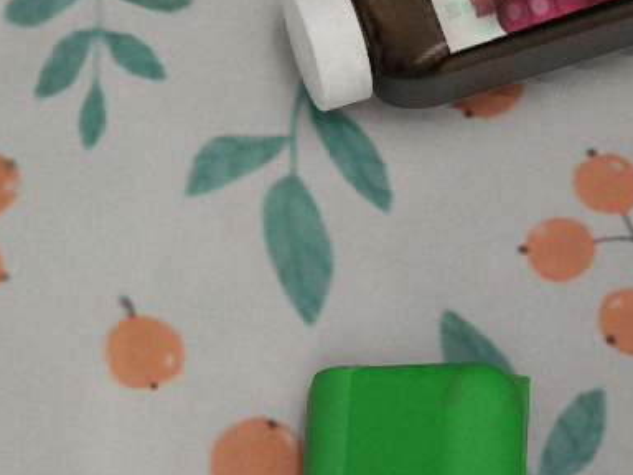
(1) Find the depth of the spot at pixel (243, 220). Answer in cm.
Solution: About 104.0 cm.
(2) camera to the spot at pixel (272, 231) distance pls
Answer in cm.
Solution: About 104.0 cm.
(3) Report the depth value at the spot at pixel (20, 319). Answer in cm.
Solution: About 102.6 cm.
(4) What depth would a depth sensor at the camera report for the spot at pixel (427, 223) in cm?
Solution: About 104.4 cm.
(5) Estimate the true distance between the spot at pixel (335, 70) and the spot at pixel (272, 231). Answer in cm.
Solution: About 5.8 cm.
